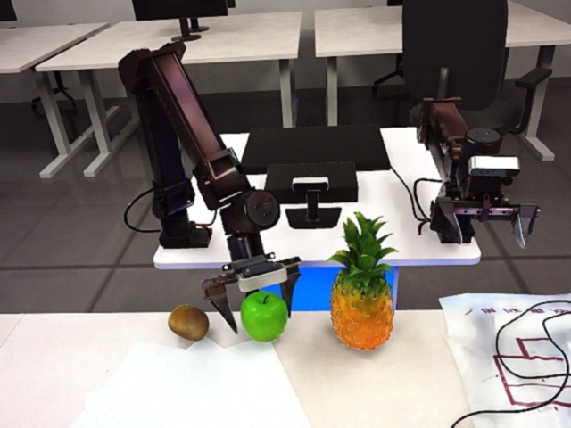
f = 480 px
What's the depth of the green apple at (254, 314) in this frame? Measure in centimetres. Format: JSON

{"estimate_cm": 76.7}

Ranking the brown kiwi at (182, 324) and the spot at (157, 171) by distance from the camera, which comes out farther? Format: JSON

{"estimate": "spot at (157, 171)"}

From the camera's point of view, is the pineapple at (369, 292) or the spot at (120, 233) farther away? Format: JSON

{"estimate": "spot at (120, 233)"}

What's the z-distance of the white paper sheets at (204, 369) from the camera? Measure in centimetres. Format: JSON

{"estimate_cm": 76.2}

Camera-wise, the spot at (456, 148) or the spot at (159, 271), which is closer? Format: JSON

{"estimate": "spot at (456, 148)"}

